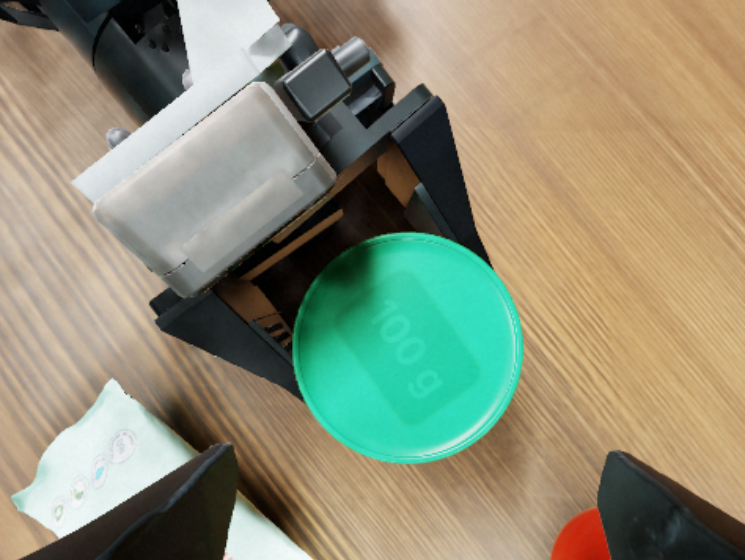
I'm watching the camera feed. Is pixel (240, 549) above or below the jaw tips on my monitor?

below

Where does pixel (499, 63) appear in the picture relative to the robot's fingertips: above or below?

above

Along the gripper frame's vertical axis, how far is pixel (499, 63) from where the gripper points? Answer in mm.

89 mm up

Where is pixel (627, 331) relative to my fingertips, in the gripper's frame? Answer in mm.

98 mm to the right; 25 mm down; 119 mm forward

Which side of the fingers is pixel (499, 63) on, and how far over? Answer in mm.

38 mm to the right

